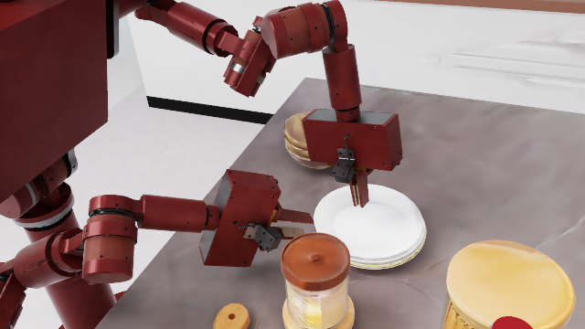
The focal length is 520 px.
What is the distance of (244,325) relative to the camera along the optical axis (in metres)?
0.730

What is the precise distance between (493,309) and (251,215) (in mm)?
395

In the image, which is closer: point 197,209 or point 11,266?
point 197,209

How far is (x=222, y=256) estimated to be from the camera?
30.01 inches

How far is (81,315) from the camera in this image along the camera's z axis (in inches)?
46.92

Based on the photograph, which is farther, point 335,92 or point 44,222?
point 44,222

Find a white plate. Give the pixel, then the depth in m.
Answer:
(388, 259), 0.791 m

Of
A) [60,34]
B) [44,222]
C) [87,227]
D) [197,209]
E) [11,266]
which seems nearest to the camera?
[87,227]

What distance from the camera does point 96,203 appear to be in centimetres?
65.6

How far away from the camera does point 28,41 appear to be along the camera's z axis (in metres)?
0.768

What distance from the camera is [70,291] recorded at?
1144 millimetres

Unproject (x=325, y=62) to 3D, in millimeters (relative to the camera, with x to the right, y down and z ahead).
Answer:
(47, -143, 731)

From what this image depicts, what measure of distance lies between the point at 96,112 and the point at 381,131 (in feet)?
1.903

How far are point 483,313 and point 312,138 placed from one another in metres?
0.450

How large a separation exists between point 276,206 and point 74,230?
11.00 inches

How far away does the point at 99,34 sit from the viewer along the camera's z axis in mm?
915

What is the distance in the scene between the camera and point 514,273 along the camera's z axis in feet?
1.436

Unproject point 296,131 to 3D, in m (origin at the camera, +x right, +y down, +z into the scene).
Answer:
(0.008, -0.067, 1.053)
